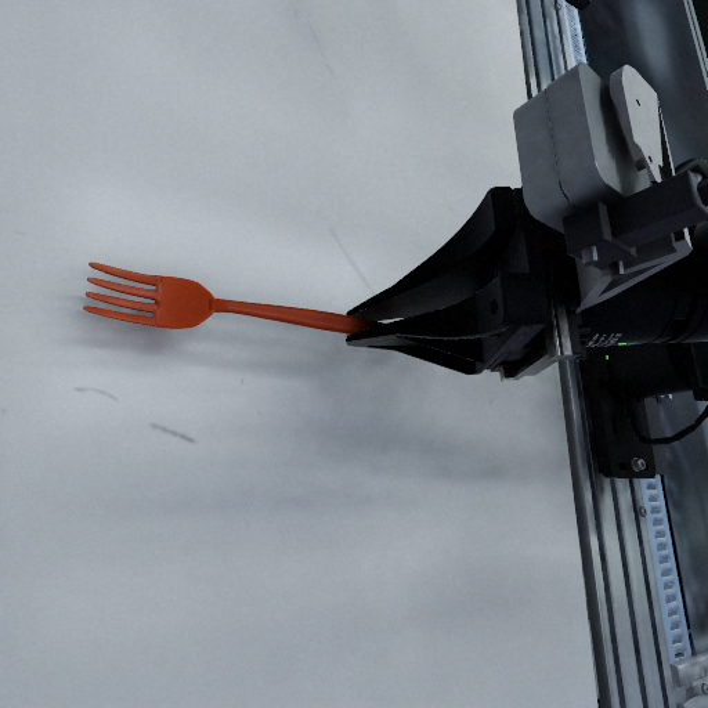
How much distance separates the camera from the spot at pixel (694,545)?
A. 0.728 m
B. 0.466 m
B.
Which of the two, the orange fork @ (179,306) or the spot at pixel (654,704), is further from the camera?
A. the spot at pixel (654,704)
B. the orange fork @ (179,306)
A.
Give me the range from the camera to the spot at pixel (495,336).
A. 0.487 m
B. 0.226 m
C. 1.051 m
B.
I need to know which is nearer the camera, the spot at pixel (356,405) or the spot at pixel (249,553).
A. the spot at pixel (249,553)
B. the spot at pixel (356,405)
A.
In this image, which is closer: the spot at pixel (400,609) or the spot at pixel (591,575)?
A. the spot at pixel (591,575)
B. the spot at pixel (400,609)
B.
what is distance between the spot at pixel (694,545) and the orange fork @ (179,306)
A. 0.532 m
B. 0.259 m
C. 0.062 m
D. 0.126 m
A.
